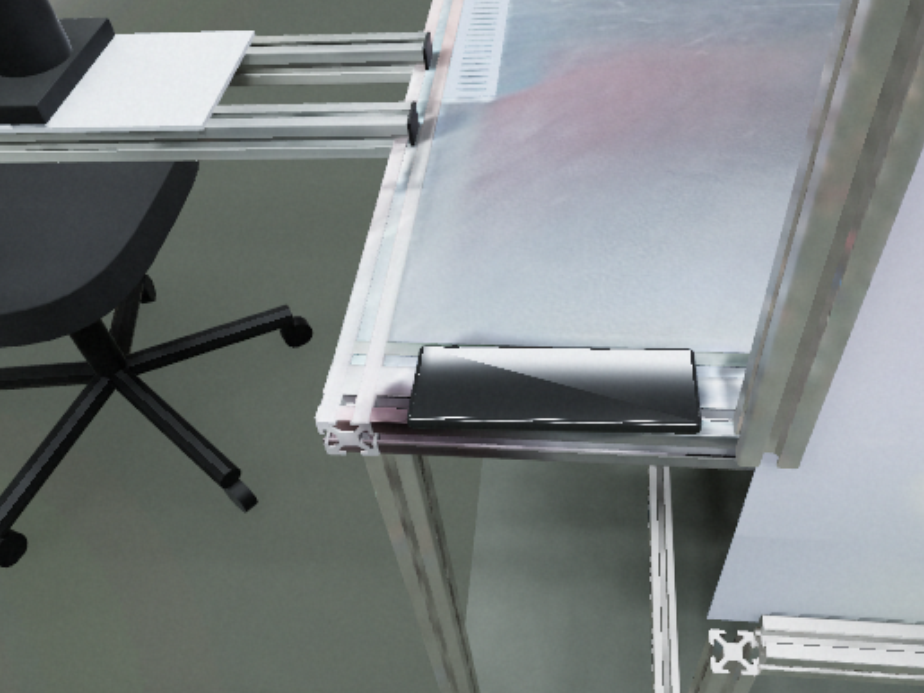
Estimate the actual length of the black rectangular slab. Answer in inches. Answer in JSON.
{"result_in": 5.9}
